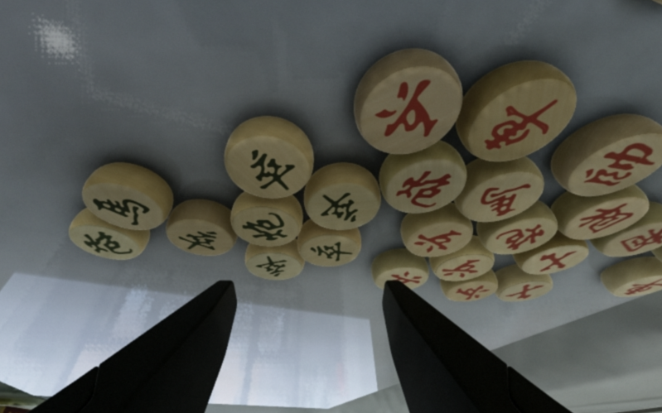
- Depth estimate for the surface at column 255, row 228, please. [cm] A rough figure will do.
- Depth: 14 centimetres.
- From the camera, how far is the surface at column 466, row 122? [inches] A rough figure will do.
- That's 4 inches.
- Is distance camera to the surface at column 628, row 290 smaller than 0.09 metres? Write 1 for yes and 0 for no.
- 0
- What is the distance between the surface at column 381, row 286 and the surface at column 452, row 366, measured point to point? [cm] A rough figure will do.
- Somewhere around 15 centimetres.
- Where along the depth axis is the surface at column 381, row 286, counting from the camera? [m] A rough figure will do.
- Approximately 0.20 metres.
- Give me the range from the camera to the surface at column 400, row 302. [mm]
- About 72 millimetres from the camera.
